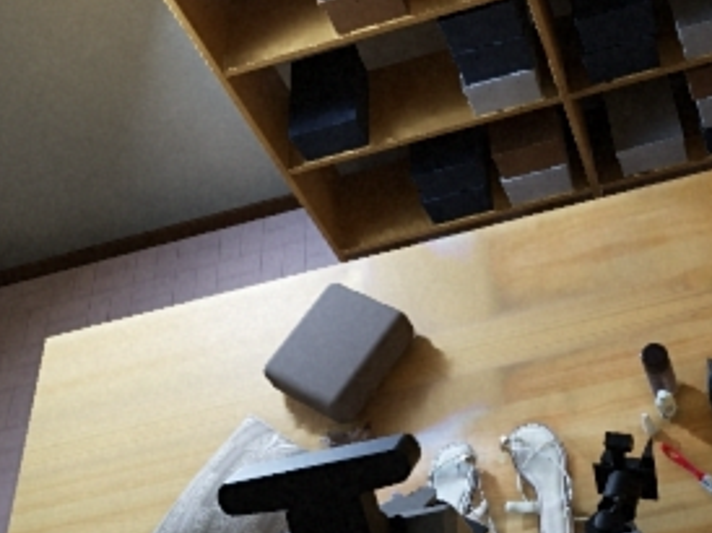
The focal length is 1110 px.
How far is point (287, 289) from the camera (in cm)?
245.4
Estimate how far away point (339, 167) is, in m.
3.597
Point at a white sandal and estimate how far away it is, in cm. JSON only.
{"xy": [552, 513], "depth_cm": 194.8}
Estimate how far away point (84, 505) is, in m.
2.261
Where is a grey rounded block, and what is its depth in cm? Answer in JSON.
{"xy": [326, 347], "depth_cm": 222.0}
